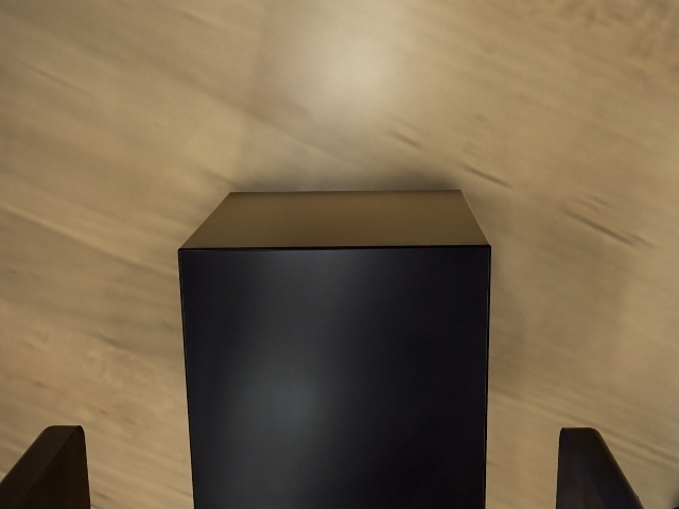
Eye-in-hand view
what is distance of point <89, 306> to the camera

Around 10.3 in.

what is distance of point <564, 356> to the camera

Around 10.3 in.

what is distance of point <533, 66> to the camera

Around 9.5 in.

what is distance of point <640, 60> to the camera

Around 9.5 in.

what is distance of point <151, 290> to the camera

Around 10.3 in.

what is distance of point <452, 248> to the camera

Around 7.3 in.

